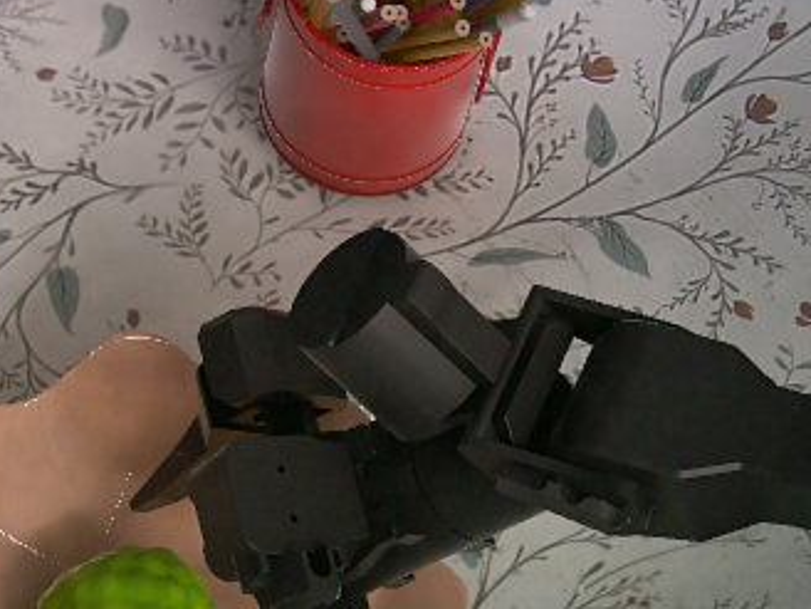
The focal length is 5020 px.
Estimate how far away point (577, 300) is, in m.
1.901
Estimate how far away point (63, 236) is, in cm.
217.8
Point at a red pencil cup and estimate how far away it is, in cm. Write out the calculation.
Pixel: (307, 110)
Edges: (266, 57), (464, 130)
Span in pixels = √((464 − 266)² + (130 − 57)²) = 211 px
Actual span ≈ 9.4 cm
Depth = focal length × actual span ÷ span in pixels = 5020 × 9.4 ÷ 211 = 223.6 cm
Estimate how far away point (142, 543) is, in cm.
209.7
